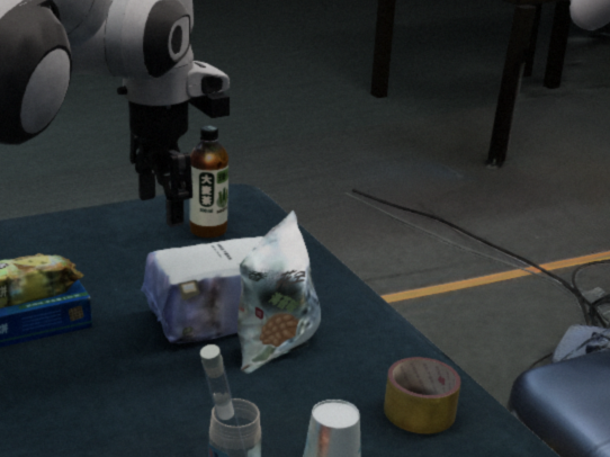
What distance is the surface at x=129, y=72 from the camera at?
Approximately 1.09 m
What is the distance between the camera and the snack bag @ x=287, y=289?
Approximately 1.34 m
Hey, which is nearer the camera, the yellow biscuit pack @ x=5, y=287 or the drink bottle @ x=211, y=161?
The yellow biscuit pack
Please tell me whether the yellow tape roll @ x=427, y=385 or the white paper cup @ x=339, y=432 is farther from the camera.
The yellow tape roll
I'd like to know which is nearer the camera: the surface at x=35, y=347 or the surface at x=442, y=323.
The surface at x=35, y=347
